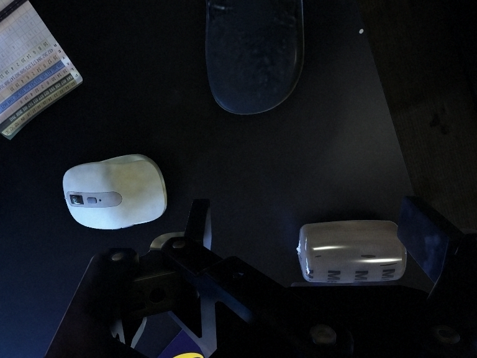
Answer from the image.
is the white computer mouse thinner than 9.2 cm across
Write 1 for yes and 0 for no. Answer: 1
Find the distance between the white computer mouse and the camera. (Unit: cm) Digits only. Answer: 29.9
